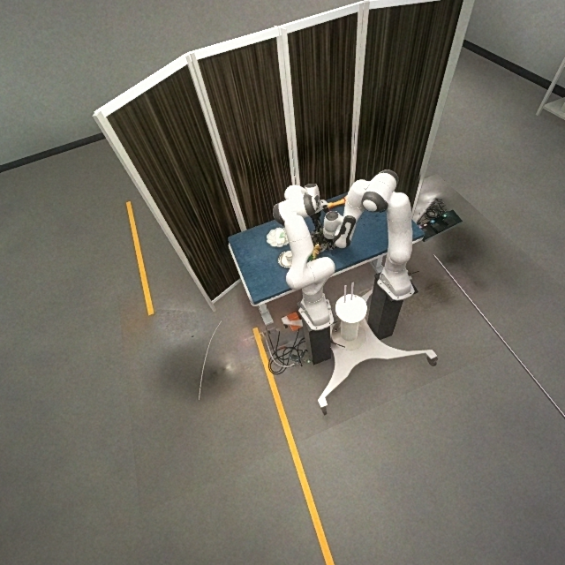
Looking at this photo, what's the depth of pixel 397,286? Round it. -> around 1.9 metres
Compute the depth of pixel 351,215 in camera coordinates. Round it. -> around 1.7 metres
Checking: how far is pixel 304,205 from my camera right now? Round it. -> around 1.6 metres
